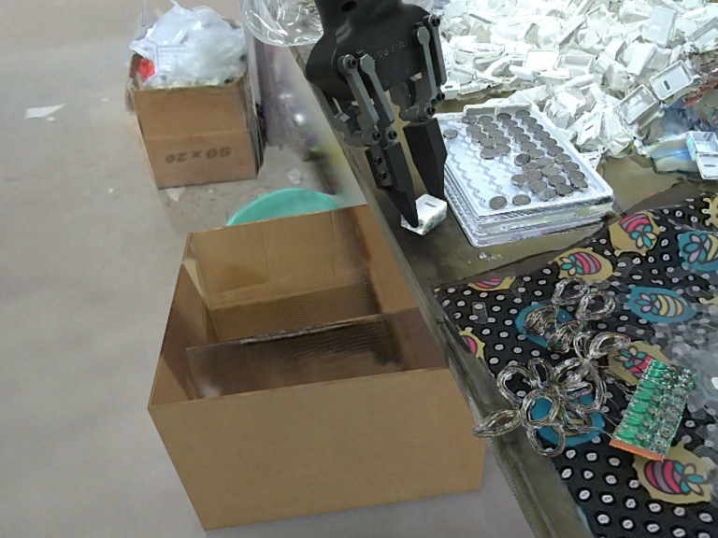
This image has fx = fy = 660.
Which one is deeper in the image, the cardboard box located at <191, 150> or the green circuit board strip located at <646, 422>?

cardboard box

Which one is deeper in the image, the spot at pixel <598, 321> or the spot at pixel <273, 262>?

spot at pixel <273, 262>

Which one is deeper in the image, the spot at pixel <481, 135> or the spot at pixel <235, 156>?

spot at pixel <235, 156>

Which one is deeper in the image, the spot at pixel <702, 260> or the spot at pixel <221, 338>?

spot at pixel <221, 338>

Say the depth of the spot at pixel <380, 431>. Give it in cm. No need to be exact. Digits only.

93

